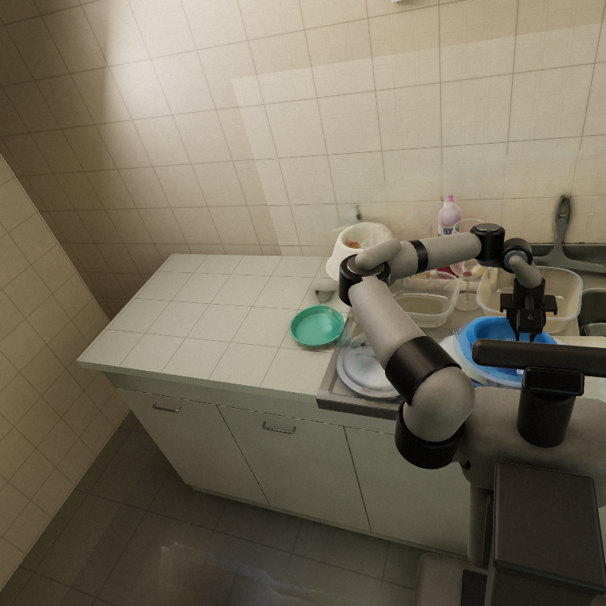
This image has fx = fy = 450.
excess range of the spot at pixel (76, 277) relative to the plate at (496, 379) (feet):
3.8
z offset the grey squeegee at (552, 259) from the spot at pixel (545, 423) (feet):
2.3
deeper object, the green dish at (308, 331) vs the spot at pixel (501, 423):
green dish at (308, 331)
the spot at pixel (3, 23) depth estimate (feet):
4.5
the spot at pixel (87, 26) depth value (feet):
4.2
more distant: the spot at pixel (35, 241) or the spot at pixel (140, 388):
spot at pixel (35, 241)
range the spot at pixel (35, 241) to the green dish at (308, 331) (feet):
4.4
